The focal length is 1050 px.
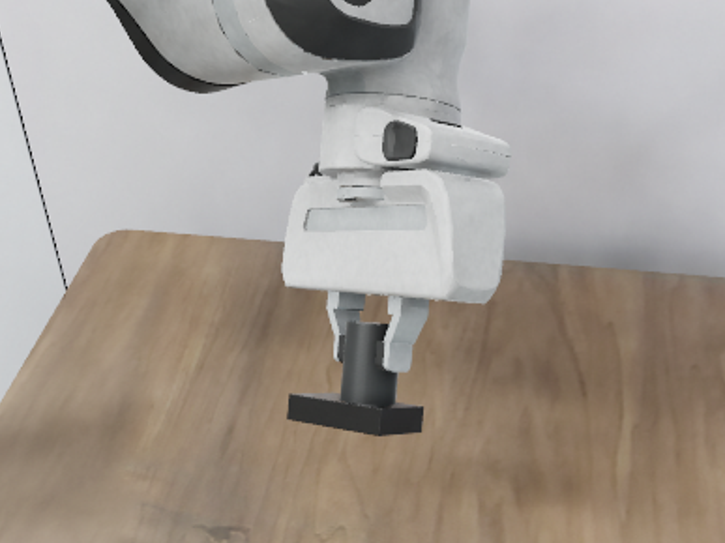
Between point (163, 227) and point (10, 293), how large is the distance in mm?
225

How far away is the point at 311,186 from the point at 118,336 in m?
0.344

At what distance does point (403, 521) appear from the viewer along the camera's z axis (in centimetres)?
80.6

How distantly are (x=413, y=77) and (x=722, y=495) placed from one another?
426mm

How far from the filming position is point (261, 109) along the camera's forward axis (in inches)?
39.32

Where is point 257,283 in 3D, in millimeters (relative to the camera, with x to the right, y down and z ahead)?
(-103, 12, 1033)

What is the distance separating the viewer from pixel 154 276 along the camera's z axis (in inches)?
41.22

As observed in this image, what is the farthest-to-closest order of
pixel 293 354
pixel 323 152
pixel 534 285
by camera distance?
pixel 534 285 > pixel 293 354 > pixel 323 152

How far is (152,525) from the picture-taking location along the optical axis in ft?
2.667

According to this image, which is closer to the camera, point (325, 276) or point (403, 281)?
point (403, 281)

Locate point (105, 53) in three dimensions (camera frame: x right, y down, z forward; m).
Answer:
(-0.238, -0.203, 0.990)

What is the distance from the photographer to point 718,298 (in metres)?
0.993

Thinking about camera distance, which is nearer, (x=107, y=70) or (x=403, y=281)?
(x=403, y=281)

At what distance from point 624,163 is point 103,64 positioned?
49.6 cm

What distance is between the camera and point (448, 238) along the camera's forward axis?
22.92 inches

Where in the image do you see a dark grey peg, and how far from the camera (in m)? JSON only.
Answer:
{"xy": [373, 405], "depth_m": 0.653}

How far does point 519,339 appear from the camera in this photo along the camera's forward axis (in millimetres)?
958

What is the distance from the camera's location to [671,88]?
91.3cm
